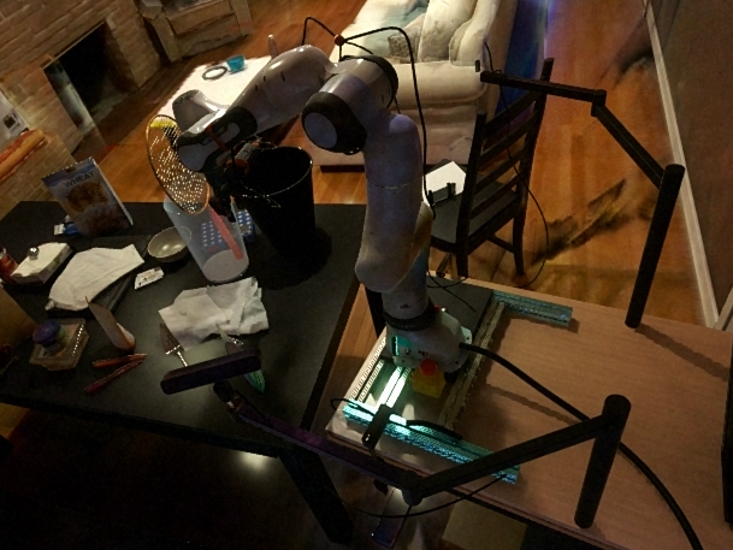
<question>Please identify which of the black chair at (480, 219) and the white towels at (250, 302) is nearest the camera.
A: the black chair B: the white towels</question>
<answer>B</answer>
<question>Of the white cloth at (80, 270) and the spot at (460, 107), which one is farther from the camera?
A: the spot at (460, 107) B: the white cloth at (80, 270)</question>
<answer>A</answer>
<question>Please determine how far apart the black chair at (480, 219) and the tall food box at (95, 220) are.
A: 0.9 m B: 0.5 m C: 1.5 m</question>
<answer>C</answer>
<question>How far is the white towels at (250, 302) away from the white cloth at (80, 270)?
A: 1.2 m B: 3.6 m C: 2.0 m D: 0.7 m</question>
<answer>D</answer>
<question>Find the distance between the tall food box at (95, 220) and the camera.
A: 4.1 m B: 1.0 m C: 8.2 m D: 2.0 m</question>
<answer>D</answer>
